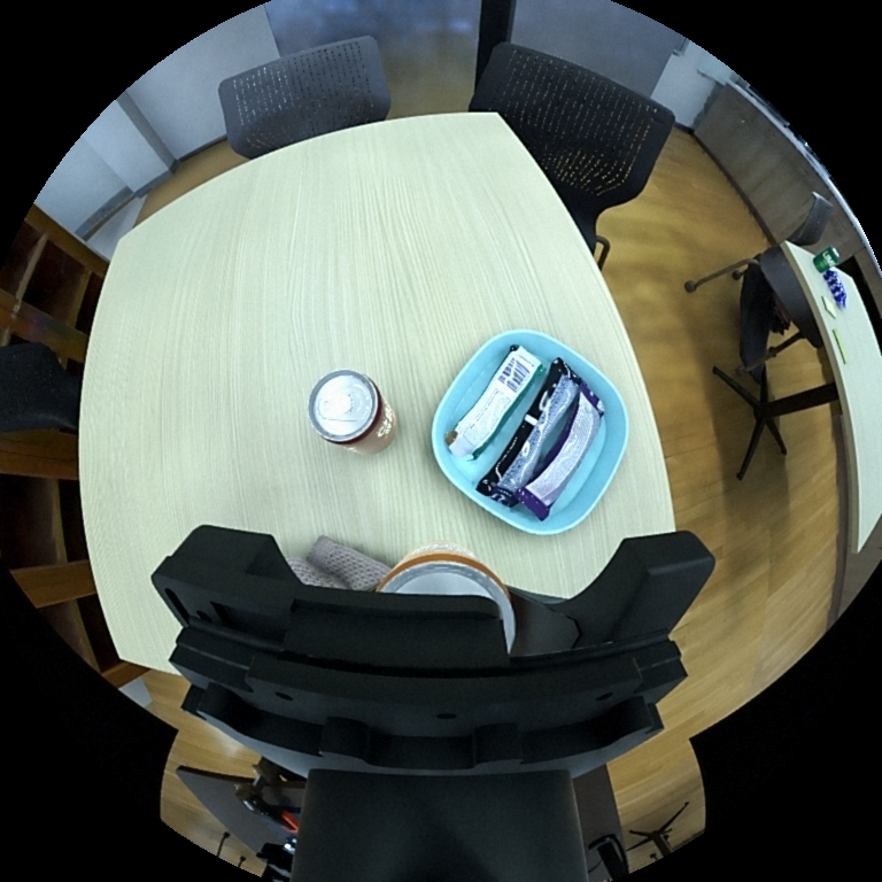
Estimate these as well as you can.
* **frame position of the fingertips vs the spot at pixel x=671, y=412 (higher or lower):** lower
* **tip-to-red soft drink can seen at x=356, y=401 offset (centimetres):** left 6.0 / up 6.4 / forward 11.2
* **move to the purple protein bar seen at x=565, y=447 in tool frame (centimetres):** right 12.1 / up 0.5 / forward 16.1
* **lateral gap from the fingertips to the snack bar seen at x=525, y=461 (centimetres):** right 8.0
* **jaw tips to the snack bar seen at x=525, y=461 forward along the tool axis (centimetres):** 15.6
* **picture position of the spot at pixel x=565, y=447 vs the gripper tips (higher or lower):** higher
